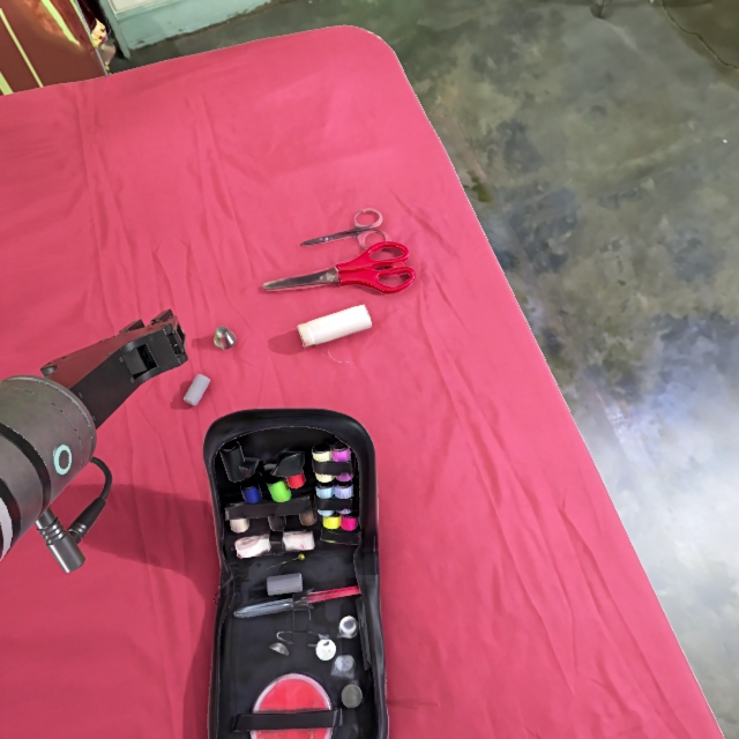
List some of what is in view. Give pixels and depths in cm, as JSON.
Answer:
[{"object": "white thread spool", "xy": [313, 328], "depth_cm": 54.1}, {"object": "small silver scissors", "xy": [319, 240], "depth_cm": 60.3}, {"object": "black sewing kit pouch", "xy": [295, 516], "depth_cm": 45.6}, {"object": "red handled scissors", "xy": [364, 270], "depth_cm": 58.4}]

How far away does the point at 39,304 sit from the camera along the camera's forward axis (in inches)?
22.56

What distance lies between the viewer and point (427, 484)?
508mm

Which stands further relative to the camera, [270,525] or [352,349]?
[352,349]

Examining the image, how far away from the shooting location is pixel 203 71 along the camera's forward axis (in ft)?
2.337

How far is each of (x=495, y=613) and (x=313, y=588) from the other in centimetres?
13.8

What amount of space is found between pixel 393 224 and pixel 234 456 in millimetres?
310

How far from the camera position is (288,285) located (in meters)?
0.580

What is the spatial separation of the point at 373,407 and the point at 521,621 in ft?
0.668

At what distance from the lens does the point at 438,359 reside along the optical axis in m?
0.556

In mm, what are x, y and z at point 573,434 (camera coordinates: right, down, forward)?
(173, 55, 528)

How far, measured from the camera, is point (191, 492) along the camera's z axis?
1.645 feet

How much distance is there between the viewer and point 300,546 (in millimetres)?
459

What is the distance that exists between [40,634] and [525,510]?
0.377m

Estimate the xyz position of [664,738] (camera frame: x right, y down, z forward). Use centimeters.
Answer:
(20.6, 25.7, 43.4)

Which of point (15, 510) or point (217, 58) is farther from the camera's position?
point (217, 58)

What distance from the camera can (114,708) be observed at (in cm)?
43.6

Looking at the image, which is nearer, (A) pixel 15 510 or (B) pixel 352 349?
(A) pixel 15 510
